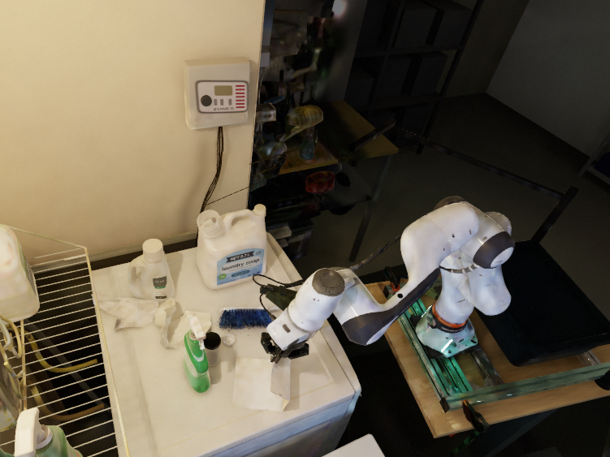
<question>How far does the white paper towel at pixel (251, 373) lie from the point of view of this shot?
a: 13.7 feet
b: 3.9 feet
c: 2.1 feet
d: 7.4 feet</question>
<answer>b</answer>
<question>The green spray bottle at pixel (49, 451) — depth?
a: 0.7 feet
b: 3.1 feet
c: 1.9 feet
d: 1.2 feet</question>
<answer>c</answer>
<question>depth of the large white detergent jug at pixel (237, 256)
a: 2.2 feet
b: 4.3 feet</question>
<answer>b</answer>
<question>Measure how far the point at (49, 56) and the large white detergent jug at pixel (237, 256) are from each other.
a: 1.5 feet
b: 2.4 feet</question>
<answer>b</answer>
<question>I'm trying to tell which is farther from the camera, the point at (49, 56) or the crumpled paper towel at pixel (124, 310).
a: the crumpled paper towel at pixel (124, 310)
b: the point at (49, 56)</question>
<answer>a</answer>
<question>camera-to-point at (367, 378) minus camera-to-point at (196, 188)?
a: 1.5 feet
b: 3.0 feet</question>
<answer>b</answer>
